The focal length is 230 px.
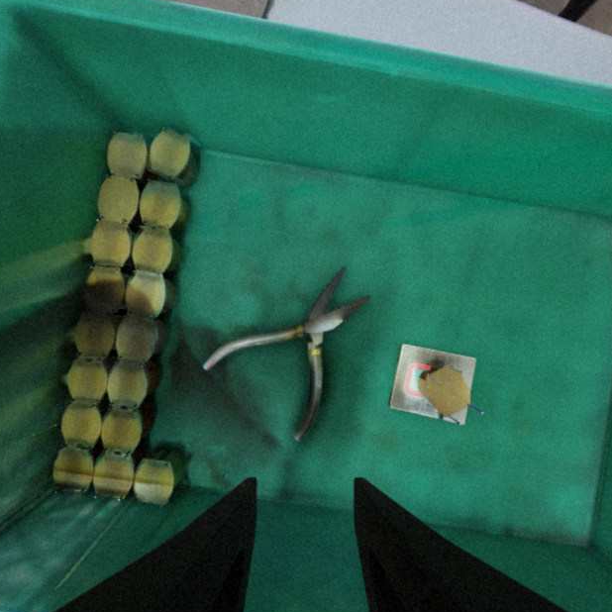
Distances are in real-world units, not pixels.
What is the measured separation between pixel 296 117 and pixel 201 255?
0.362 feet

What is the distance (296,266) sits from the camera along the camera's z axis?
6.83 inches

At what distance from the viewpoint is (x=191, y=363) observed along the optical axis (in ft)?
0.553

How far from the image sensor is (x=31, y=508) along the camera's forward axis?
5.23 inches

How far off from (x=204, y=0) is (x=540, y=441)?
5.409 ft

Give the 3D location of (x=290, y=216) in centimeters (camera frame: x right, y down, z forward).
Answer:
(-1.2, -6.9, 17.4)

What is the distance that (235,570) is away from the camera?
4.9cm

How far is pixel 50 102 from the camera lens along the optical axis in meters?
0.121

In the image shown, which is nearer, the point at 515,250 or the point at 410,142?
the point at 410,142

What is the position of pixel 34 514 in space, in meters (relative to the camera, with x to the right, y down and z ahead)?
(-0.164, 0.126, 0.131)

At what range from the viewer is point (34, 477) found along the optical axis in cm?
13.6

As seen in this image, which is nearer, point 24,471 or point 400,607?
point 400,607

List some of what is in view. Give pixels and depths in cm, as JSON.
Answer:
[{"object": "yellow coil", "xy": [115, 463], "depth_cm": 14.8}, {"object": "pliers", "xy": [315, 321], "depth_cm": 16.3}]

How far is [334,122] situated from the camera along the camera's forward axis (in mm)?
135

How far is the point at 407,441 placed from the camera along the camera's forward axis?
0.173 meters

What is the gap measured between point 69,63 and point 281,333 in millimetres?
193

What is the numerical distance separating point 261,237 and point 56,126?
0.413 feet
